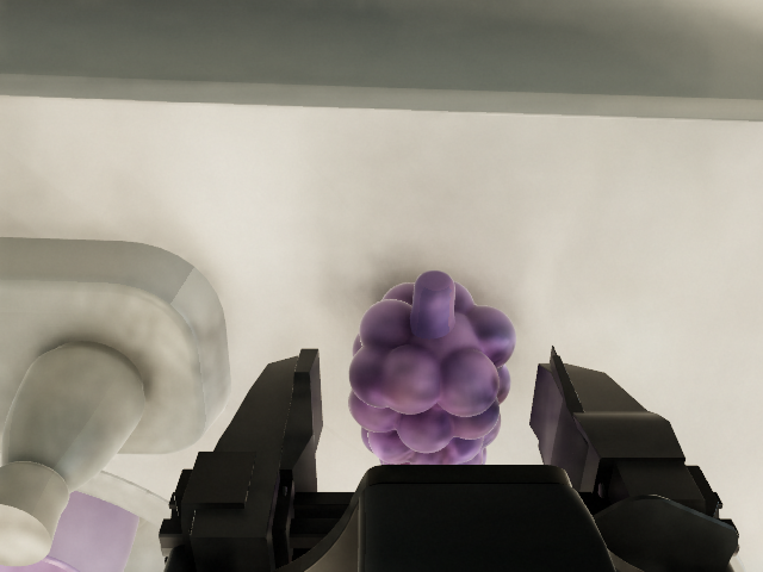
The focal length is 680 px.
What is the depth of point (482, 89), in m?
0.174
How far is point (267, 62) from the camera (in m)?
0.192
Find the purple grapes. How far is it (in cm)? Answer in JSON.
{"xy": [403, 350], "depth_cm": 14.6}
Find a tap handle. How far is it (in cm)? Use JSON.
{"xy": [84, 391], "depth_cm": 14.9}
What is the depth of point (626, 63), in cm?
20.9
